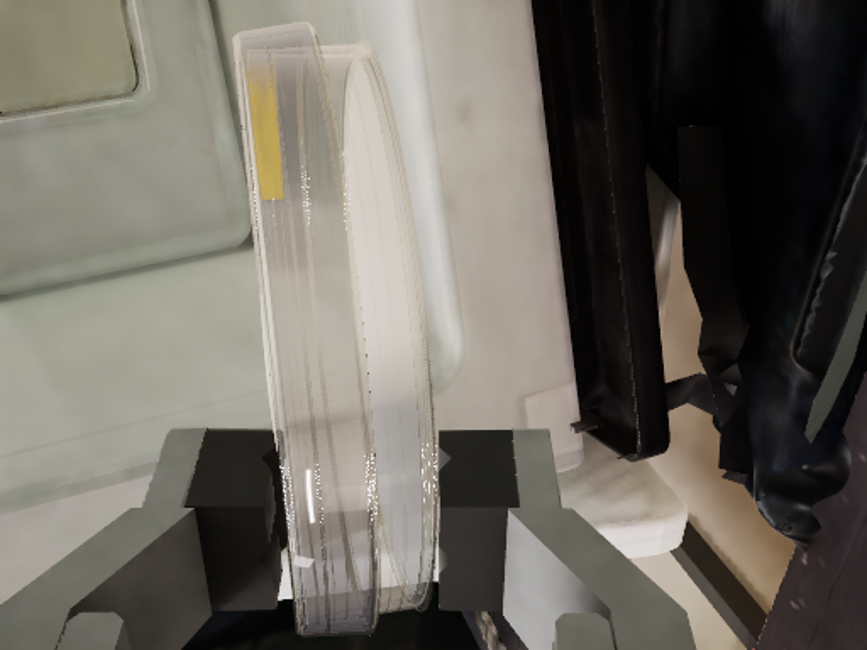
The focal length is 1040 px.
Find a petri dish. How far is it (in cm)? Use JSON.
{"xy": [302, 334], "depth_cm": 12.0}
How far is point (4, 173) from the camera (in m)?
0.47
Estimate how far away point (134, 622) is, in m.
0.12
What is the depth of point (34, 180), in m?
0.47
